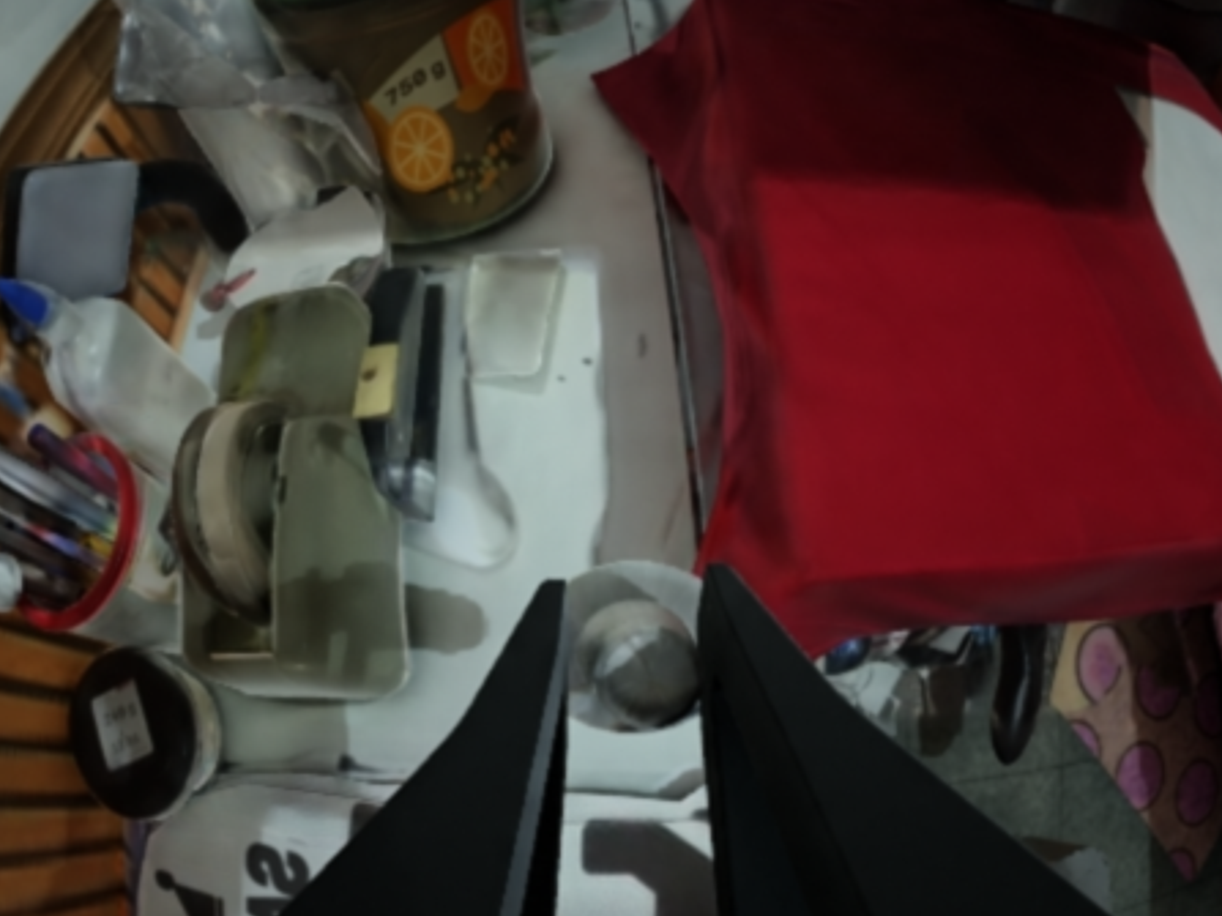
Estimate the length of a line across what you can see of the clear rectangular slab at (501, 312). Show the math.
Physical size ≈ 4.7 cm
Edge pixels: (467, 310), (549, 315)
Size in pixels = √((549 - 467)² + (315 - 310)²) = 82 px
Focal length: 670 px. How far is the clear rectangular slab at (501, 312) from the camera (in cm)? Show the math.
Depth = focal length · physical size / size in pixels = 670 · 4.7 / 82 = 38.4 cm
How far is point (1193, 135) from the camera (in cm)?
27.6
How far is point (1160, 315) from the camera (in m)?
0.229
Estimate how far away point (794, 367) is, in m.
0.230
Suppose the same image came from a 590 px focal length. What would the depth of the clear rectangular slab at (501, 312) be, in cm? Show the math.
Depth = focal length · physical size / size in pixels = 590 · 4.7 / 82 = 33.8 cm
